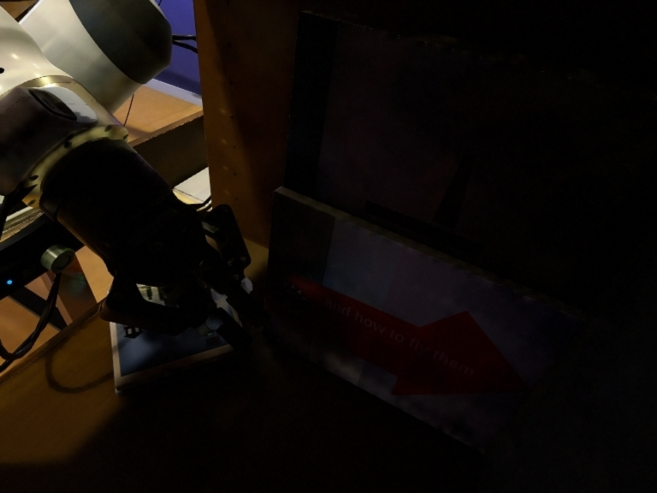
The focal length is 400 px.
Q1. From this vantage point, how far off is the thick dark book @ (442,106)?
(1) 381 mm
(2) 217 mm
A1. 2

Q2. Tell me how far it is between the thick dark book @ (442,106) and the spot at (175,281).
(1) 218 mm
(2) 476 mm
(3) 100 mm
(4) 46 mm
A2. 1

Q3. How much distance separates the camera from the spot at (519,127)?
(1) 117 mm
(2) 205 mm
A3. 2

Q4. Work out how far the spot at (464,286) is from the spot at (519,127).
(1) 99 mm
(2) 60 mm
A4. 1

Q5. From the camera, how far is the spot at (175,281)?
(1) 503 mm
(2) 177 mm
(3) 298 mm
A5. 3

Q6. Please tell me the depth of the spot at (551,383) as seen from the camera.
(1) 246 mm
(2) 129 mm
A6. 1

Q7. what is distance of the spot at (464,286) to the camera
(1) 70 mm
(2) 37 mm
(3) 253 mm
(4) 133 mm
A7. 3

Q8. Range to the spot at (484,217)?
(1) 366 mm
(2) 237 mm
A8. 2

